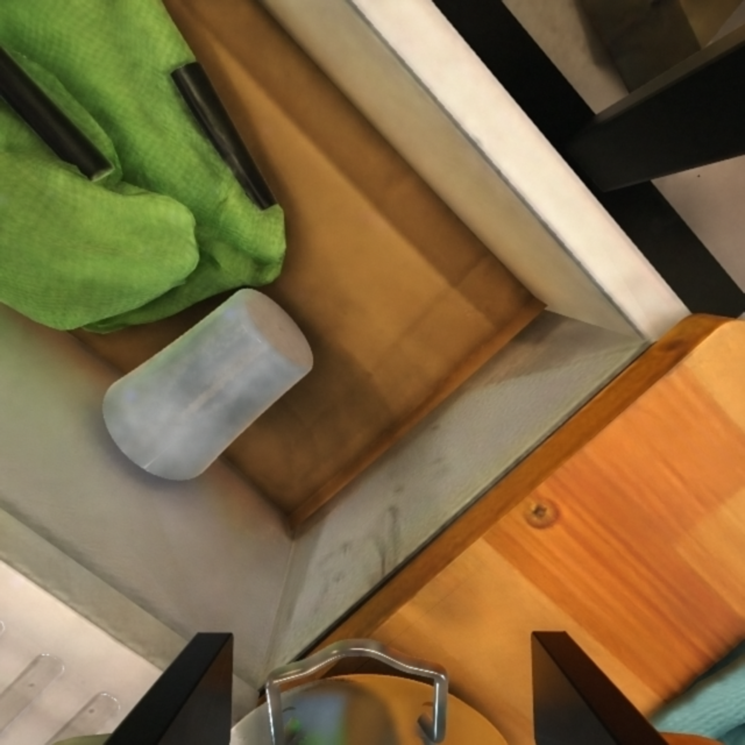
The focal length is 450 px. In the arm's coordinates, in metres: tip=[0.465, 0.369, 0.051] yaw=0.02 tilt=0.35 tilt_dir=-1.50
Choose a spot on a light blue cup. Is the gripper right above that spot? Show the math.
Light blue cup: pixel (190, 426)
Where the gripper would land: (372, 434)
Gap right in the image: about -0.064 m
Gap up in the image: about 0.026 m
Image right, in the arm's axes = (cos(yaw), sin(yaw)) = (cos(0.02), sin(0.02)) = (1.000, 0.020)
Image up, in the arm's axes = (-sin(yaw), cos(yaw)) = (-0.020, 1.000)
Move = gap right * image right + gap up * image up = -0.064 * (1.000, 0.020) + 0.026 * (-0.020, 1.000) = (-0.065, 0.025) m
Goal = tip + move = (0.465, 0.369) + (-0.065, 0.025) = (0.400, 0.394) m
Distance to move = sqrt((-0.065)^2 + 0.025^2) = 0.070 m
Lined up (within 0.02 m)? 0.070 >= 0.02, so no
